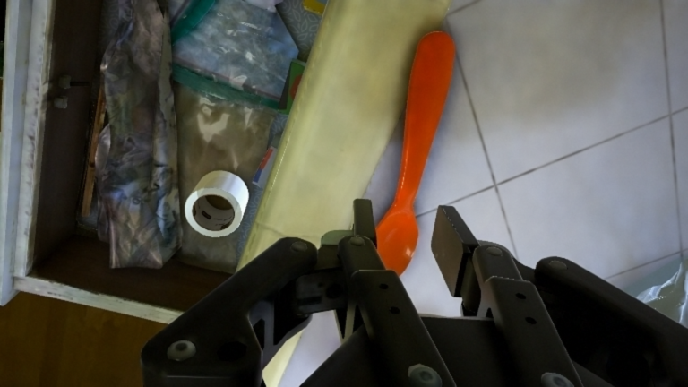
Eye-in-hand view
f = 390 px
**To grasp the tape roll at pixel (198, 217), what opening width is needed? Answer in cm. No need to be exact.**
6 centimeters

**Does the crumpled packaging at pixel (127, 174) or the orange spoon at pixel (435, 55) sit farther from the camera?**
the crumpled packaging

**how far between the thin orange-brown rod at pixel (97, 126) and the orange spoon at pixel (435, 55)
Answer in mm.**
358 millimeters

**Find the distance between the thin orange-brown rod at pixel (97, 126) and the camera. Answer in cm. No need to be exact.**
40 centimeters

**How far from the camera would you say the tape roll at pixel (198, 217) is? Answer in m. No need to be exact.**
0.42 meters

